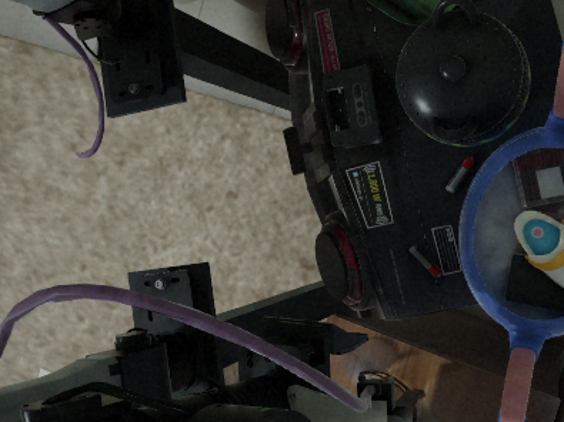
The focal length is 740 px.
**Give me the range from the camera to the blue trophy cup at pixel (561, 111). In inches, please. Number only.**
21.5

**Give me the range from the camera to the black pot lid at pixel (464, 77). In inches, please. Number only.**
26.2

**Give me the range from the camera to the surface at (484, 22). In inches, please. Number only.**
26.4

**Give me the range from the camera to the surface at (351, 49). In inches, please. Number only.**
33.8

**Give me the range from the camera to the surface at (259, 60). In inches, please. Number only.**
46.7

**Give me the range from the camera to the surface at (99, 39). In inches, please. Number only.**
34.3

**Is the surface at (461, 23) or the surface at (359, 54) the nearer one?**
surface at (461, 23)

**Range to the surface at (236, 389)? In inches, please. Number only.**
18.9

